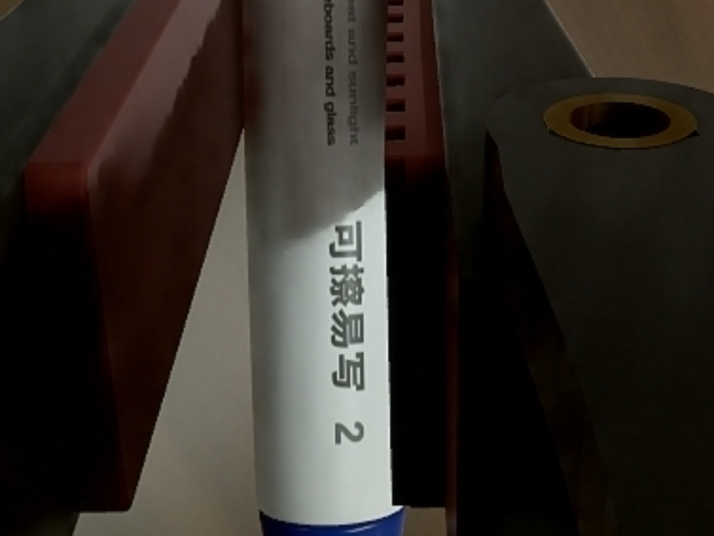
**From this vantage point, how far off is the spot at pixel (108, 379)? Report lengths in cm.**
about 6.8 cm

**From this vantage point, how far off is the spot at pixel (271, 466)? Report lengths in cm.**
about 12.8 cm

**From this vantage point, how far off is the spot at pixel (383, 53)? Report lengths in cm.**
about 12.2 cm

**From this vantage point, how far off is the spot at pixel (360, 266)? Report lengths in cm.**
about 12.3 cm

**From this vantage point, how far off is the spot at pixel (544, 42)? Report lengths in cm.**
about 7.5 cm

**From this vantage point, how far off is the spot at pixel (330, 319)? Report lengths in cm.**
about 12.3 cm

